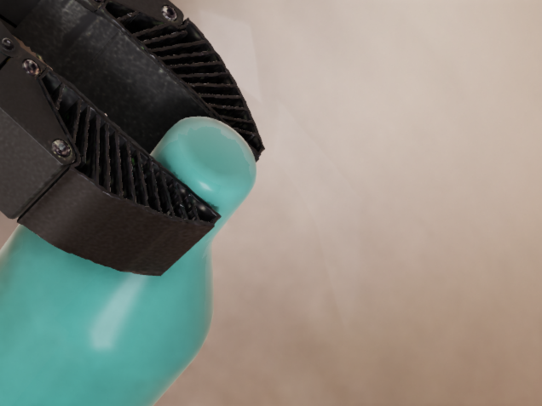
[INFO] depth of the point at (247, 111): 60 cm.
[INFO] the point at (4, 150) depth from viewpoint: 55 cm.
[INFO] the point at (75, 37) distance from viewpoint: 59 cm.
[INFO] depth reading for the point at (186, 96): 59 cm.
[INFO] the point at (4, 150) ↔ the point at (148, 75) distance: 6 cm.
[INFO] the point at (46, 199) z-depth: 55 cm.
